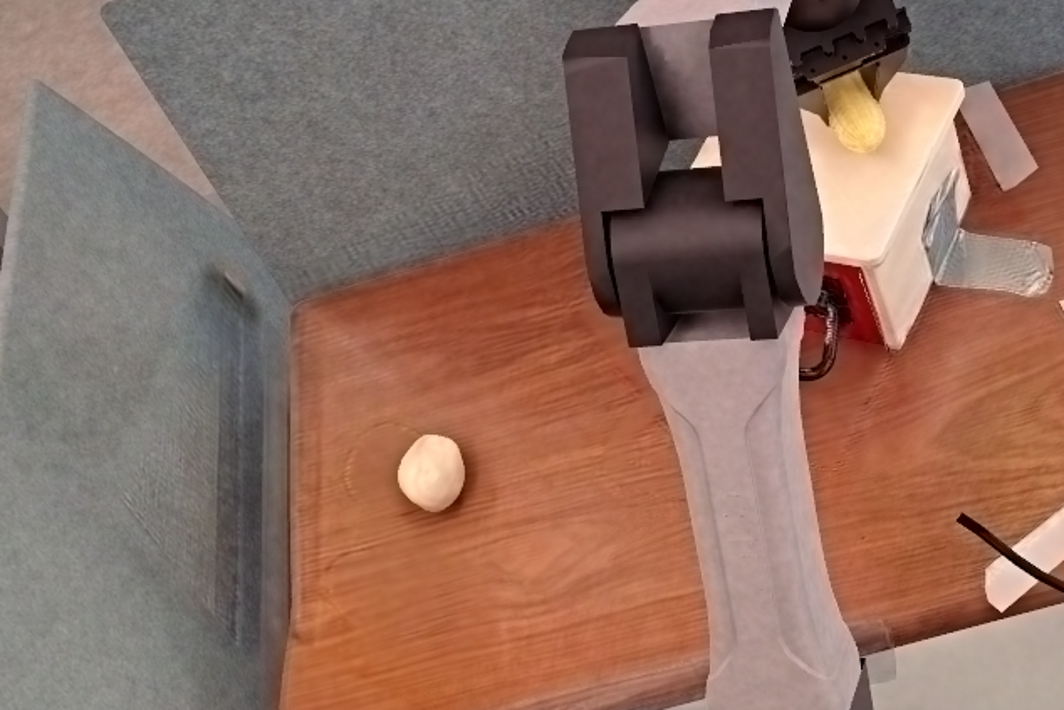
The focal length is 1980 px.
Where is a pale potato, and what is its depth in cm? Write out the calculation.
Pixel: (428, 477)
Opposite edges: (414, 502), (453, 440)
Size in the image = √((453 − 414)² + (502 − 440)²) = 73 px
Real size ≈ 4.7 cm
Distance = focal length × real size ÷ size in the image = 1980 × 4.7 ÷ 73 = 127.5 cm
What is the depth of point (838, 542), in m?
1.182
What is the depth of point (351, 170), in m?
1.374
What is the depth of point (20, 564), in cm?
120.5
